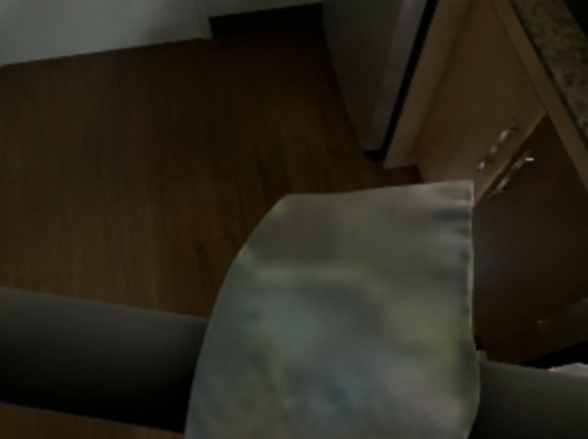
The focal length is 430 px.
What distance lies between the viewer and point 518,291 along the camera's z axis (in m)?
1.13

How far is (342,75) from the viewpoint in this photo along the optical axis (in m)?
1.86

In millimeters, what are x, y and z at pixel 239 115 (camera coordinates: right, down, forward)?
(-231, -414, 1957)

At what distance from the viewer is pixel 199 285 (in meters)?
1.57

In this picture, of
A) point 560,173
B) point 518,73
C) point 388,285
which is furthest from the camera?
point 518,73

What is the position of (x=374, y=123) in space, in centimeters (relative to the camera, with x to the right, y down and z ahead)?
(29.5, -31.7, 162.3)

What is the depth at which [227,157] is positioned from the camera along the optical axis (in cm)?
184.8

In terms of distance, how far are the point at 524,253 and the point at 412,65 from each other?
0.68 meters

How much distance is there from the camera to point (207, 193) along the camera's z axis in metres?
1.76

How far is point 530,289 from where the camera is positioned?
107.7 cm

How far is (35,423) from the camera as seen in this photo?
52.09 inches

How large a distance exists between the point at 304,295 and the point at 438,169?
1553 mm

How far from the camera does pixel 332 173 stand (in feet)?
5.94

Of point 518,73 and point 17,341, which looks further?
point 518,73

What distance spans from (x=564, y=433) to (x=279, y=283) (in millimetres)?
53

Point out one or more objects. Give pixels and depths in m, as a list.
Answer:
- cabinet door (480, 141): 1.242 m
- cloth (330, 363): 0.056 m

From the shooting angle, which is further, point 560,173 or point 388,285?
point 560,173

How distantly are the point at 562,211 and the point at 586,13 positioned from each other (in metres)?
0.39
